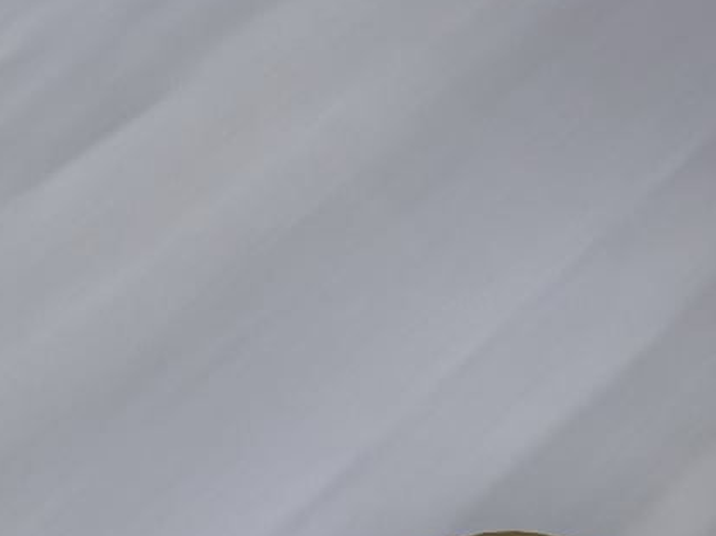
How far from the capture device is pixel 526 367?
0.674 feet

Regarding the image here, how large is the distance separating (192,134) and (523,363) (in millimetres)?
80

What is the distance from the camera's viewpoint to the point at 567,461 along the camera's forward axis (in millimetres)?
201

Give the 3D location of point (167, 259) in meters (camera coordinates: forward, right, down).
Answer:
(0.209, -0.037, -0.002)

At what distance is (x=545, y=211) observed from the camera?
215 millimetres

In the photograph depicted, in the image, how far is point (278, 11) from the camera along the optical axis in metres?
0.226

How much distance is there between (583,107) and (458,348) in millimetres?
58

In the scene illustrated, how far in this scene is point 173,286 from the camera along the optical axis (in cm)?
20.8

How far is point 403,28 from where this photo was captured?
22.6cm

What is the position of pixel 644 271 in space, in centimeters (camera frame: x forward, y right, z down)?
(21.2, 5.6, 0.1)

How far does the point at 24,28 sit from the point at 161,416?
0.087 meters

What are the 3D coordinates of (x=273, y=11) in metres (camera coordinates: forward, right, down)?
(0.226, -0.018, -0.054)

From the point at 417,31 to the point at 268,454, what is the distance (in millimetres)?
93

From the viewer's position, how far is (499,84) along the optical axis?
0.223 m

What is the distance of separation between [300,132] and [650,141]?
7.1cm

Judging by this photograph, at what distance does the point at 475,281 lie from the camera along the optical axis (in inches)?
8.27

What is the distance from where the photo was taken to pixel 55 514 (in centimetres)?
19.5

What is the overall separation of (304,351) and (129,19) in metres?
0.080
